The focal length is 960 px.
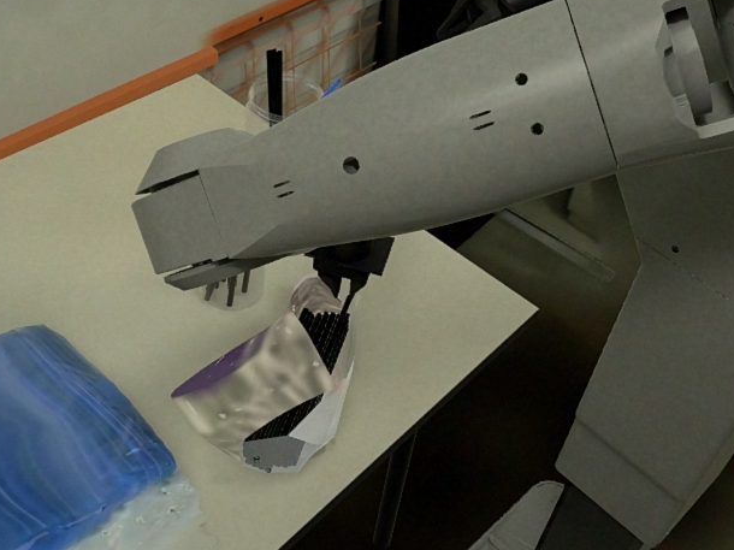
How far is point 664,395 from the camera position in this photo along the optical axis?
0.991 m

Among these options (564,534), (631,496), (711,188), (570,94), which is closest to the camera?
(570,94)

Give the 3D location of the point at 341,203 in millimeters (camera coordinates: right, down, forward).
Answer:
(-16, -44, 598)

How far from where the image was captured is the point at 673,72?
538 mm

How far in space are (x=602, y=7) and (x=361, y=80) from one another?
155mm

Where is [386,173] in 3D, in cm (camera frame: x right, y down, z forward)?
(1.2, -6.1, 58.0)

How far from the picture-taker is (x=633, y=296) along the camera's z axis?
3.133 ft

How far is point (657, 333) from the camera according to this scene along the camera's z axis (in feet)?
3.135

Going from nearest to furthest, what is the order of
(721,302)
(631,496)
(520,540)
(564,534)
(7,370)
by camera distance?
(721,302)
(631,496)
(7,370)
(564,534)
(520,540)

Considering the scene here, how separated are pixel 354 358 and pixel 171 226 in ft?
2.142

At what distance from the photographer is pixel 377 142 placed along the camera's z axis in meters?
0.577

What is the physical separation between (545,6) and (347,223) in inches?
7.08

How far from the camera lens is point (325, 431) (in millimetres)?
1171

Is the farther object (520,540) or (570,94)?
(520,540)

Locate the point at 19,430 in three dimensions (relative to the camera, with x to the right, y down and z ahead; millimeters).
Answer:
(-417, 186, 1167)

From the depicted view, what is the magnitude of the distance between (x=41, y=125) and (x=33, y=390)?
0.552m

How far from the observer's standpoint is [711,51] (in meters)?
0.759

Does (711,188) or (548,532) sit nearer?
(711,188)

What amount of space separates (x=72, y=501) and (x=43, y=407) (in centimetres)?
13.5

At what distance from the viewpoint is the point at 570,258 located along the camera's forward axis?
8.335ft

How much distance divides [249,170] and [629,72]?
0.799 ft

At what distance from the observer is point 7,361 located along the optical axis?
1.241 metres

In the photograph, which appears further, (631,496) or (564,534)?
(564,534)
